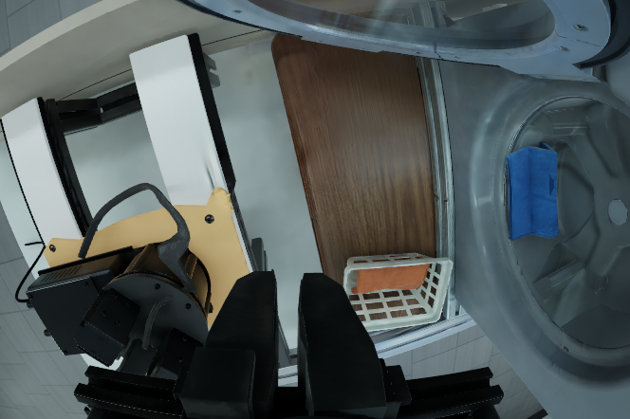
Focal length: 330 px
Depth-wise, along the approach, the white plastic basket at column 386, row 323 lies in front of the fingers by 25.0 centimetres.
Depth-wise, along the approach, the blue cloth at column 540, row 161 lies in front of the fingers by 18.8 centimetres.
Depth-wise, along the approach, pixel column 230, row 172 lies in front of the fingers by 20.3 centimetres.
Depth-wise, along the approach, pixel column 628, row 176 lies in front of the fingers by 10.6 centimetres.
Depth-wise, along the approach, pixel column 499, row 133 lies in front of the fingers by 21.5 centimetres.
Aligning the fingers with the white plastic basket at column 386, row 323, as seen in the wrist camera, takes a vertical move of 22.8 centimetres down.
The side-to-side move that centers the gripper on the blue cloth at column 540, row 161 is 25.7 centimetres to the right.
